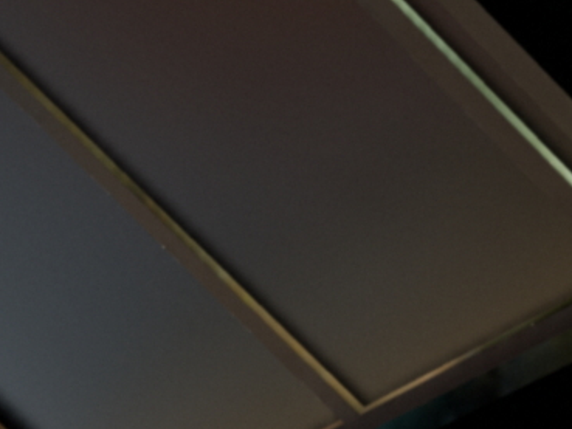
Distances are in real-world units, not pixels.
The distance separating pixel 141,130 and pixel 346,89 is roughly 44 cm.
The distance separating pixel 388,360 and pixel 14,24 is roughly 91 cm.
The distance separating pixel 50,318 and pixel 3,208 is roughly 28 cm.
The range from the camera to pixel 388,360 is 309 cm.
